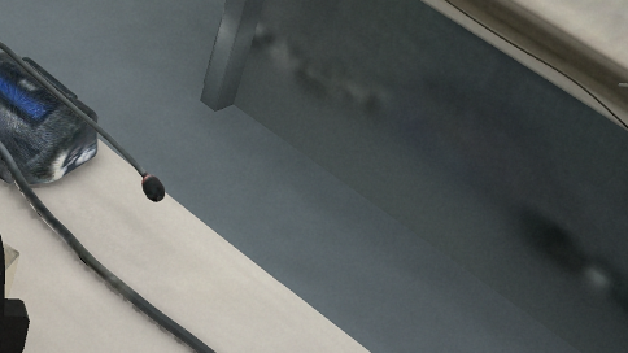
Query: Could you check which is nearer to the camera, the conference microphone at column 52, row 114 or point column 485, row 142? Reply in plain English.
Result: Of the two, the conference microphone at column 52, row 114 and point column 485, row 142, the one nearest the camera is the conference microphone at column 52, row 114.
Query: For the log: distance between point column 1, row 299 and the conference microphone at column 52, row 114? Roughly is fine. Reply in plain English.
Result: Point column 1, row 299 and the conference microphone at column 52, row 114 sit about 3 feet from each other.
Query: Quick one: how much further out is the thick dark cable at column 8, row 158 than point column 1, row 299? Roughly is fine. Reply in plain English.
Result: The thick dark cable at column 8, row 158 is farther from the camera than point column 1, row 299 by 3 feet.
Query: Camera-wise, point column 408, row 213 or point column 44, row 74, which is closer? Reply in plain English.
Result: Looking at point column 408, row 213 and point column 44, row 74, the camera sits closer to point column 44, row 74.
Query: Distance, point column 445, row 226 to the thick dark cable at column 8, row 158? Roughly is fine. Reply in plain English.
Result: The thick dark cable at column 8, row 158 lies at a distance from point column 445, row 226 of about 5 feet.
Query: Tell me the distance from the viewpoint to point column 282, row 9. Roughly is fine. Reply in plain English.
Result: The distance from the camera to point column 282, row 9 is 12 feet.
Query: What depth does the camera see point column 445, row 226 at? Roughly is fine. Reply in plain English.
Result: The scene depth at point column 445, row 226 is 12 feet.
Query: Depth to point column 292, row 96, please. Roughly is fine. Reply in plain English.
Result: The range from the camera to point column 292, row 96 is 12 feet.
